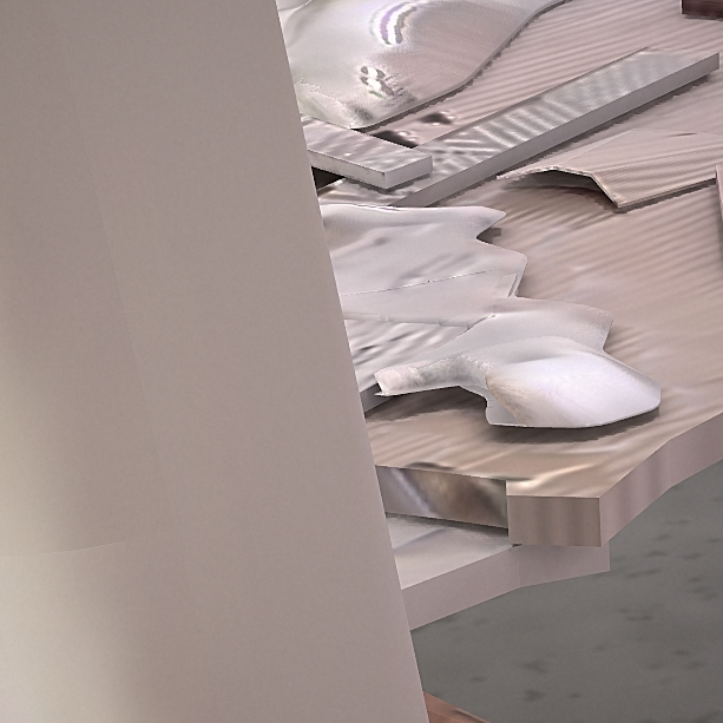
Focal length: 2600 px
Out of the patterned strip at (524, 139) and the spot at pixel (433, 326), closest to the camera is the spot at pixel (433, 326).
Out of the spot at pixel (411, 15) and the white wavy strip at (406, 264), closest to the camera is the white wavy strip at (406, 264).
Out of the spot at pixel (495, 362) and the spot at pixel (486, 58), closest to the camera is the spot at pixel (495, 362).
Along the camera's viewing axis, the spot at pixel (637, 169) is 1101 mm out.
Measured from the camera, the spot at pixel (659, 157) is 1116 mm away.
